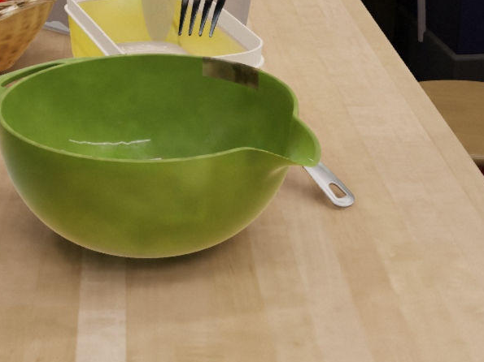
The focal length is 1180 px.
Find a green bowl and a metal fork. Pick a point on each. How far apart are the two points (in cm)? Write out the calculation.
Green bowl: pixel (145, 157), depth: about 82.3 cm
Metal fork: pixel (220, 3), depth: about 69.1 cm
Gap across the image: about 10.6 cm
Depth gap = 82.3 - 69.1 = 13.2 cm
Distance = sqrt(gap across the image^2 + depth gap^2) = sqrt(10.6^2 + 13.2^2) = 16.9 cm
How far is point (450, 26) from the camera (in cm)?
230.8
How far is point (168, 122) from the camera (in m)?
0.827
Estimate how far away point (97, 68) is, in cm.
81.3
